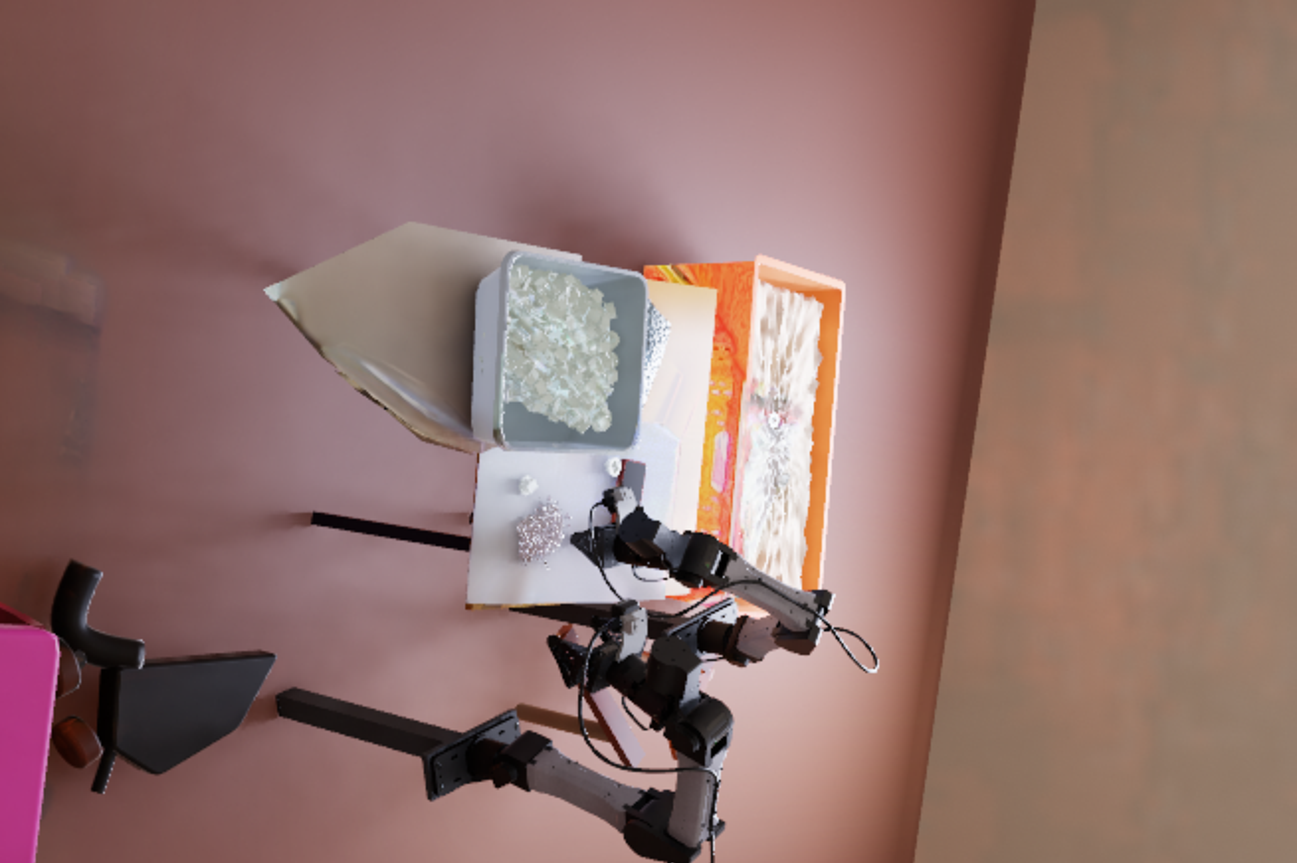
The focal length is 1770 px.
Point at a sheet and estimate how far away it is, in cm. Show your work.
Location: (410, 361)
Edges: (366, 397), (444, 227)
Size in the image = sqrt((444 - 366)^2 + (397 - 227)^2) = 187 px
Physical size ≈ 29.6 cm
Distance from the camera = focal length * physical size / size in the image = 1770 * 29.6 / 187 = 280.2 cm
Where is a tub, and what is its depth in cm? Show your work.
Location: (529, 343)
Edges: (554, 453), (564, 259)
Size in the image = sqrt((564 - 554)^2 + (453 - 259)^2) = 194 px
Physical size ≈ 30.0 cm
Distance from the camera = focal length * physical size / size in the image = 1770 * 30.0 / 194 = 273.7 cm
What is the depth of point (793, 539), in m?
3.88
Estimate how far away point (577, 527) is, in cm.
301.5
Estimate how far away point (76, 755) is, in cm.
279.9
